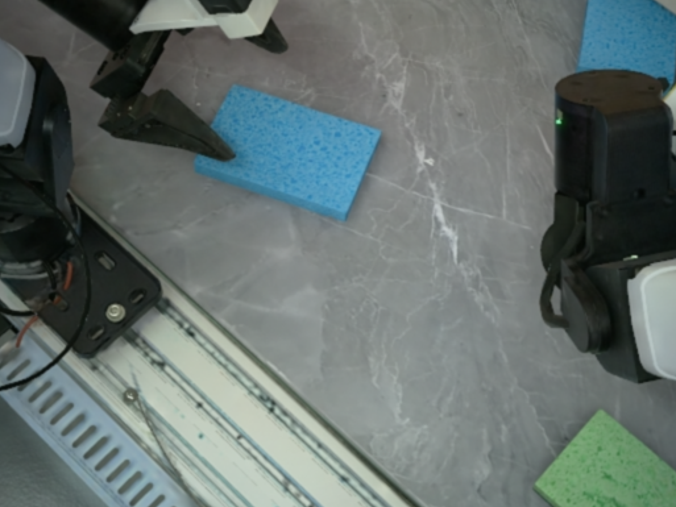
Quick one: depth of the blue cleaning sponge seen at 328,146? Use a full sentence.
In this image, the depth of the blue cleaning sponge seen at 328,146 is roughly 74.7 centimeters.
Is the green cleaning sponge seen at 616,494 or is the spot at 622,187 the farther one from the camera? Use a full sentence.
Of the green cleaning sponge seen at 616,494 and the spot at 622,187, the one with the larger depth is the green cleaning sponge seen at 616,494.
From the camera, how far is the spot at 360,308? Use a full sentence.
In camera coordinates, the spot at 360,308 has a depth of 70.8 centimeters.
Is the spot at 232,88 more distant from the camera than 34 centimeters? Reply YES or NO.
YES
I want to know how far the spot at 232,88 is from the green cleaning sponge seen at 616,494. Use a full sentence.
The spot at 232,88 and the green cleaning sponge seen at 616,494 sit about 39.9 centimeters from each other.
please estimate depth for the spot at 66,332
Use a full sentence.
The range from the camera to the spot at 66,332 is 67.0 centimeters.
